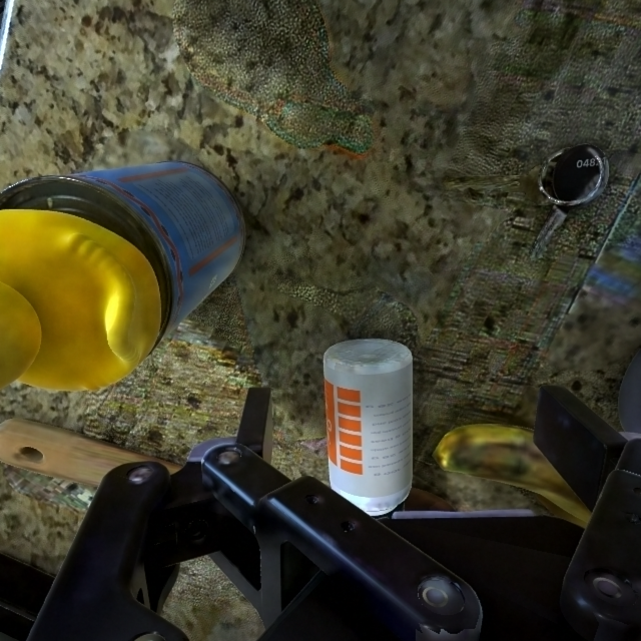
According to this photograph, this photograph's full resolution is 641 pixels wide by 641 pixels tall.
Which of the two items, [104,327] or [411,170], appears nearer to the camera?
[104,327]

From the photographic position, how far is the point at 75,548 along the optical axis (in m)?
0.086

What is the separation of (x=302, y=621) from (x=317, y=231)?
22.3cm

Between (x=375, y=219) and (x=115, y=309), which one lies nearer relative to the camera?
(x=115, y=309)

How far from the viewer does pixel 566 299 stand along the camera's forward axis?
0.909 ft

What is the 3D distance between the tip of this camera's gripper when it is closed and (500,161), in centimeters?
15.0

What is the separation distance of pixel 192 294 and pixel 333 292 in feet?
0.338

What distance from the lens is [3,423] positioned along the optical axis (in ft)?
1.081

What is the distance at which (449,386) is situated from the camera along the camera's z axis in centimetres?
30.2

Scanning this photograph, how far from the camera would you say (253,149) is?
0.870ft

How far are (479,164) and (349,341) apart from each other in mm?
118

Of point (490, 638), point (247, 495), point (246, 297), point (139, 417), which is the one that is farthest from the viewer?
point (139, 417)

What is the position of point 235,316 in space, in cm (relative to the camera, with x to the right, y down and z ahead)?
(-5.1, -0.2, 30.0)

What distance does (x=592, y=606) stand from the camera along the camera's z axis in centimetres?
6.9

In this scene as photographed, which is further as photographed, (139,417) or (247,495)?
(139,417)

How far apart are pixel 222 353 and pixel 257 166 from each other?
11.4 cm

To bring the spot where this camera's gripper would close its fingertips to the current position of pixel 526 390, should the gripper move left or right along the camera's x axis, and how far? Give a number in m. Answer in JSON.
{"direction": "right", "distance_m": 0.097}

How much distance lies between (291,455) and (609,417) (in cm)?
19.8

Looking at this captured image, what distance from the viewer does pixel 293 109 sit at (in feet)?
0.841

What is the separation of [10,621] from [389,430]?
1.245 feet

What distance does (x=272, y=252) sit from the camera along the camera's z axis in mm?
284

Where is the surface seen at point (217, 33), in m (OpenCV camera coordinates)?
(-0.051, -0.143, 0.248)

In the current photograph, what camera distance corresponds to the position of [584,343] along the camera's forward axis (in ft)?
0.934

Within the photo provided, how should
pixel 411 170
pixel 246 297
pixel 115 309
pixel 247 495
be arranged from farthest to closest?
pixel 246 297
pixel 411 170
pixel 115 309
pixel 247 495

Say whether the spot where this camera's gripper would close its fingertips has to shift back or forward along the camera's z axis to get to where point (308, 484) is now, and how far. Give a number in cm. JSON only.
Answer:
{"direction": "back", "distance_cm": 7.9}

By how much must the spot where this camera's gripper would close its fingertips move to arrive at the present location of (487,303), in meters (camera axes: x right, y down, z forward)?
(0.068, -0.035, 0.108)

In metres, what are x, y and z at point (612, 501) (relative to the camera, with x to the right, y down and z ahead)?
(0.053, 0.033, 0.090)
